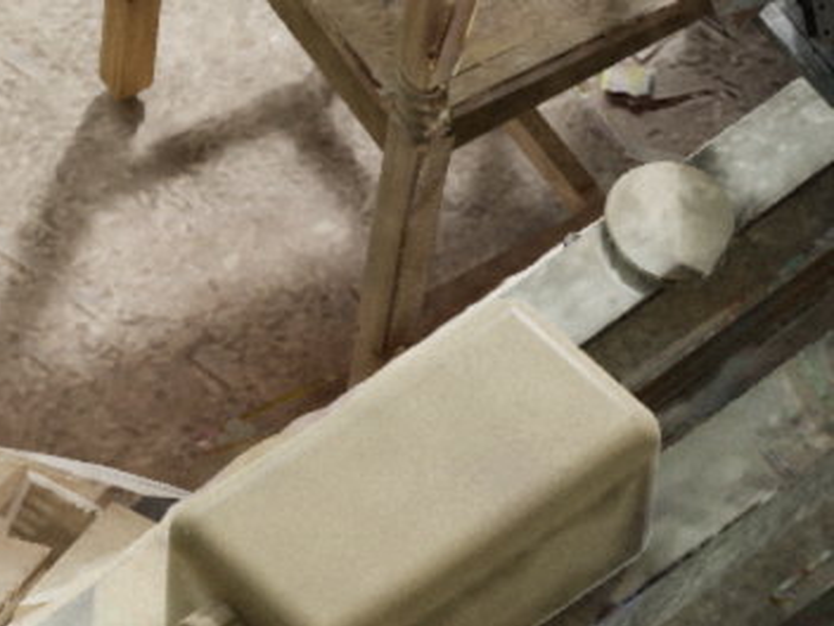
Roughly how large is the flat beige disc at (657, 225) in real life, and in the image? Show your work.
Actual span ≈ 8.1 cm
Edge pixels: (604, 225), (733, 225)
Apparent span = 733 - 604 = 129 px
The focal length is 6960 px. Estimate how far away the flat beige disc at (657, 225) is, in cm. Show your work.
Distance from the camera = focal length × actual span / apparent span = 6960 × 8.1 / 129 = 437.0 cm
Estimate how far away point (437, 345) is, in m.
4.134
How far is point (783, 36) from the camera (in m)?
4.299
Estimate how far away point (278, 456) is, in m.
4.085
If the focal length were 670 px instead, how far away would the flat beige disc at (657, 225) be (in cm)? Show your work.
Distance from the camera = focal length × actual span / apparent span = 670 × 8.1 / 129 = 42.1 cm
